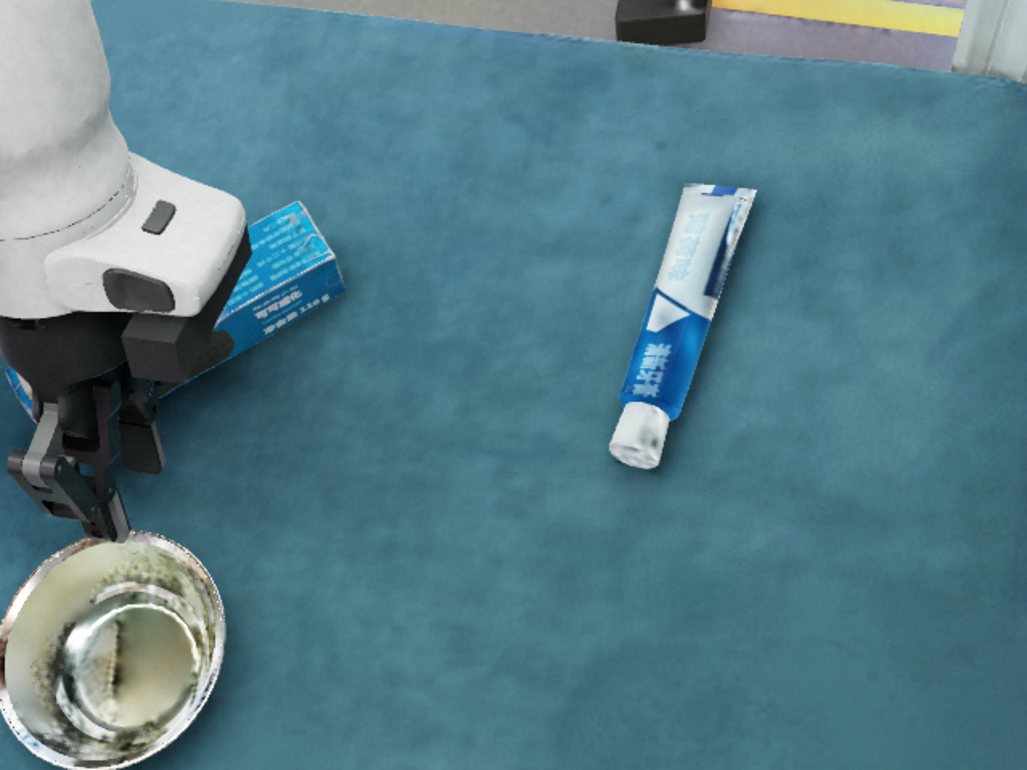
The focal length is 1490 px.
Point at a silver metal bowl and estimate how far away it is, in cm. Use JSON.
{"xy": [105, 700], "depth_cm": 82.4}
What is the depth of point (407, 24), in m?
1.04
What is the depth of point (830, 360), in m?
0.86
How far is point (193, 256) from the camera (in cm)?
64.7
